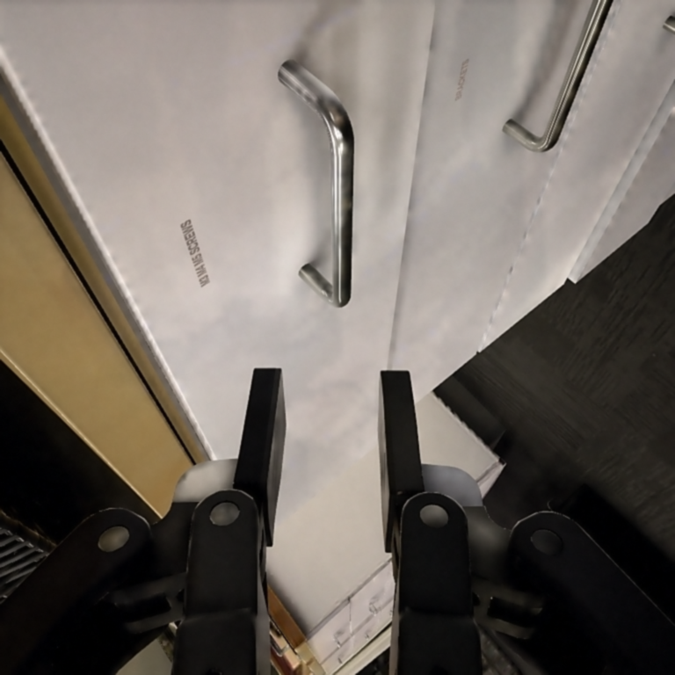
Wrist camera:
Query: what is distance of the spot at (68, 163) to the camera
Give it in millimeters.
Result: The depth is 159 millimeters.
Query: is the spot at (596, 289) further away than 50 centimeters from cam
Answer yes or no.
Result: Yes
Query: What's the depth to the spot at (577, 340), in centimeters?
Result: It's 135.5 centimeters away.
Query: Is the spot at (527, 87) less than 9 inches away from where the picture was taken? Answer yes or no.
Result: No
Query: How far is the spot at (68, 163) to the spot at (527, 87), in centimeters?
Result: About 23.7 centimeters apart.
